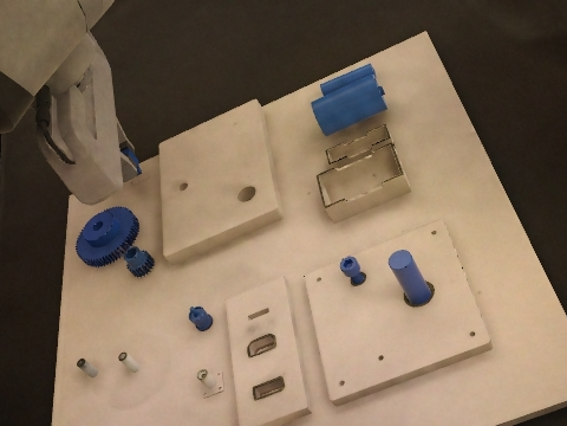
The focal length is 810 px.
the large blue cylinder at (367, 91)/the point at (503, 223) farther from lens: The large blue cylinder at (367, 91).
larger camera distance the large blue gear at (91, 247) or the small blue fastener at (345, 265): The large blue gear.
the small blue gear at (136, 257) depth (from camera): 67.8 centimeters.
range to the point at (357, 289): 57.1 centimeters.
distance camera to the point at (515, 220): 56.1 centimeters.
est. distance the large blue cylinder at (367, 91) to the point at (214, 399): 27.8 centimeters.
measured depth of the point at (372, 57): 74.4 centimeters.
